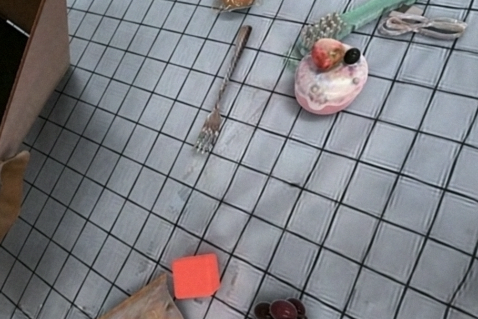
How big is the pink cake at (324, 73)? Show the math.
Physical span ≈ 6.5 cm
Edges: (303, 57), (355, 97)
Span in pixels = sqrt((355 - 303)^2 + (97 - 57)^2) = 66 px
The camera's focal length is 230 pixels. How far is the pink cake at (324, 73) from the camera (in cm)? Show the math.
Distance = focal length * physical span / span in pixels = 230 * 6.5 / 66 = 22.7 cm
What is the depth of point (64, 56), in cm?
29.1
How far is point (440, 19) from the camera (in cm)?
23.6
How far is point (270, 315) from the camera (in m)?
0.21
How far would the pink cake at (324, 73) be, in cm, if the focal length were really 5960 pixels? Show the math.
Distance = focal length * physical span / span in pixels = 5960 * 6.5 / 66 = 587.0 cm
